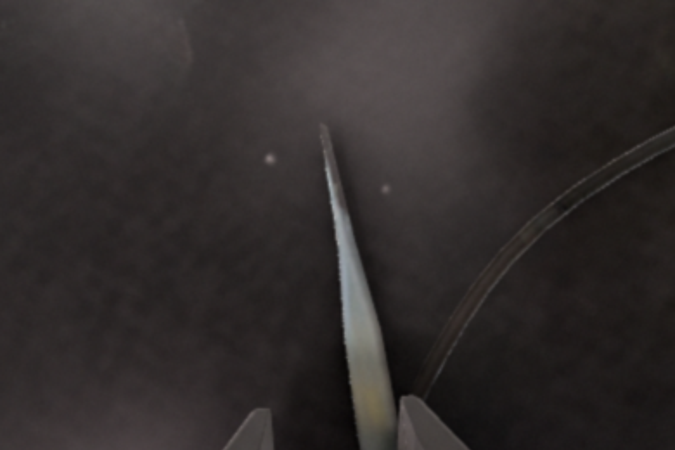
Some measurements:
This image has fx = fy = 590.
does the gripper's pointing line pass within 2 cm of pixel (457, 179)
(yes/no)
No
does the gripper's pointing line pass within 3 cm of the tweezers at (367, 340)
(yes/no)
Yes
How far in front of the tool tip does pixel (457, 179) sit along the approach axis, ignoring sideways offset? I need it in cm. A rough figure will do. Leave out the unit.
4
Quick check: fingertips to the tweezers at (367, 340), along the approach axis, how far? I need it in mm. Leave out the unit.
17
